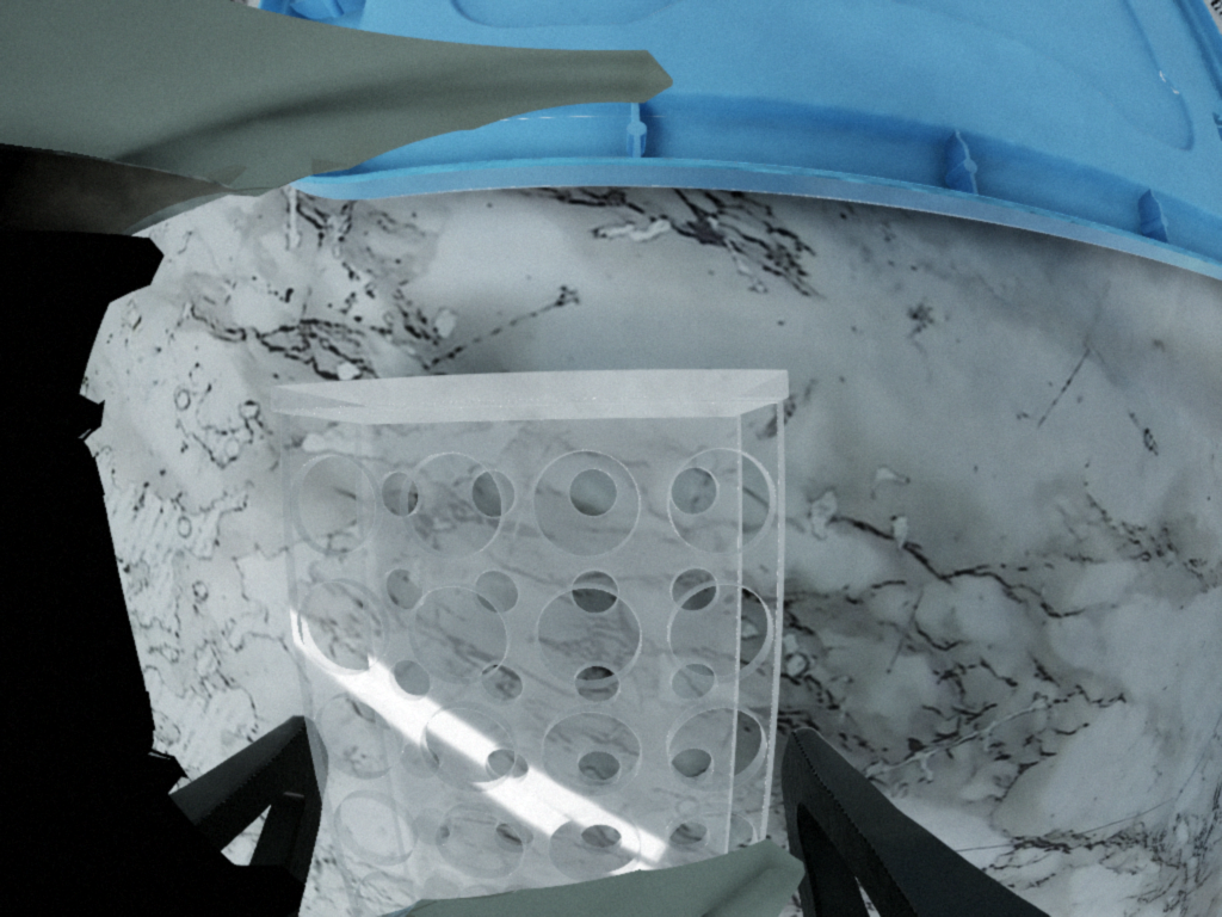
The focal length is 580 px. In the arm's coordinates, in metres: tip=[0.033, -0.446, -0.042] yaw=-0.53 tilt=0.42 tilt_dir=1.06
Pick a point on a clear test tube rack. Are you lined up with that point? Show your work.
Clear test tube rack: at (517, 445)
Going straight down, the gripper lands at: (551, 737)
Gap right in the image ≈ -0.002 m
Gap up in the image ≈ 0.058 m
Image right, in the arm's axes = (cos(yaw), sin(yaw)) = (cos(-0.53), sin(-0.53)) = (0.863, -0.506)
Image up, in the arm's axes = (-sin(yaw), cos(yaw)) = (0.506, 0.863)
Move = gap right * image right + gap up * image up = -0.002 * (0.863, -0.506) + 0.058 * (0.506, 0.863) = (0.028, 0.051) m
New position = tip + move = (0.033, -0.446) + (0.028, 0.051) = (0.061, -0.395) m
Length of the move = sqrt(0.028^2 + 0.051^2) = 0.058 m
Lined up (within 0.02 m)? 0.058 >= 0.02, so no
